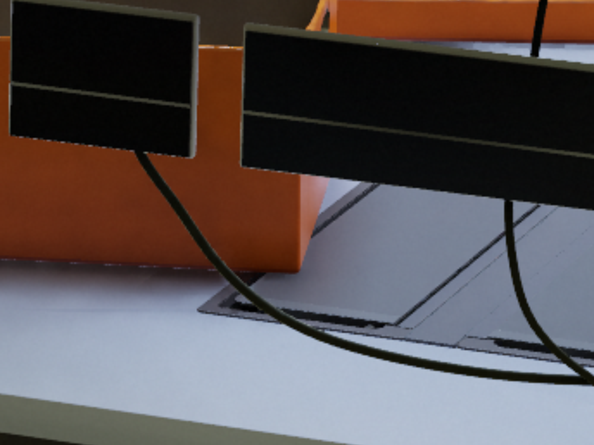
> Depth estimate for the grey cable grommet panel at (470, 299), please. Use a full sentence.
Relative to the camera, the grey cable grommet panel at (470, 299) sits at a depth of 4.38 meters.
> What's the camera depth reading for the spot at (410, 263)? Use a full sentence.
From the viewpoint of this photo, the spot at (410, 263) is 4.45 meters away.
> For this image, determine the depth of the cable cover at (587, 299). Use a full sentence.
The camera depth at the cable cover at (587, 299) is 4.38 meters.
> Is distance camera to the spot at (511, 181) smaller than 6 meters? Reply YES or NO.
YES
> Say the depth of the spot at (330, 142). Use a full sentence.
The spot at (330, 142) appears at a camera distance of 4.04 meters.
